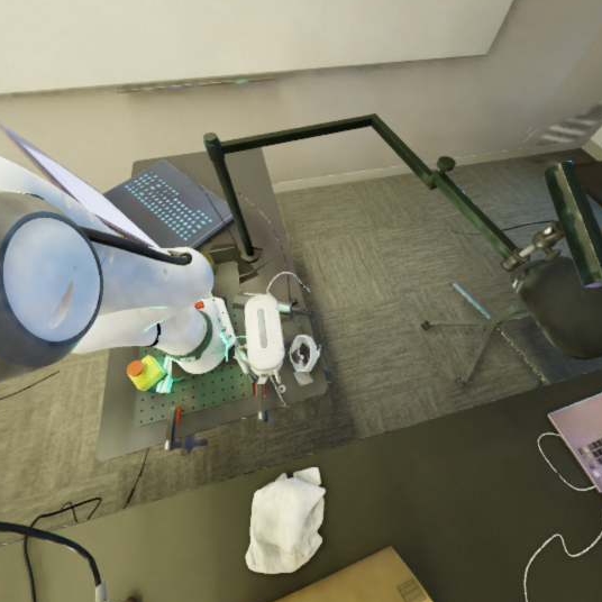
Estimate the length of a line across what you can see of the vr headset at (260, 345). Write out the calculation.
Actual size ≈ 22.7 cm
Edges: (255, 380), (269, 292)
Size in pixels = sqrt((269 - 255)^2 + (380 - 292)^2) = 89 px
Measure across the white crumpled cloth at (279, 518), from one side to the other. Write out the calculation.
Actual size ≈ 18.8 cm
Edges: (251, 517), (322, 522)
Size in pixels = sqrt((322 - 251)^2 + (522 - 517)^2) = 71 px
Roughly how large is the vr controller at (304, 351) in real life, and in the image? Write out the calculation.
Actual size ≈ 9.1 cm
Edges: (295, 370), (311, 338)
Size in pixels = sqrt((311 - 295)^2 + (370 - 338)^2) = 36 px
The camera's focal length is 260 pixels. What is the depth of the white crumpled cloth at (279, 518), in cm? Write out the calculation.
Depth = focal length * actual size / size in pixels = 260 * 18.8 / 71 = 68.8 cm
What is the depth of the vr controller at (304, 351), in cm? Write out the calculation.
Depth = focal length * actual size / size in pixels = 260 * 9.1 / 36 = 65.7 cm
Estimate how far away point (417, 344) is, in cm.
170.8
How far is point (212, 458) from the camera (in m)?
1.366
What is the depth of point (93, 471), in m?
1.328
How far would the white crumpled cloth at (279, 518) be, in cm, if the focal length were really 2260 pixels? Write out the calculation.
Depth = focal length * actual size / size in pixels = 2260 * 18.8 / 71 = 598.4 cm
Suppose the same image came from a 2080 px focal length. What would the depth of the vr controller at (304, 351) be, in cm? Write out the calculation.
Depth = focal length * actual size / size in pixels = 2080 * 9.1 / 36 = 525.8 cm
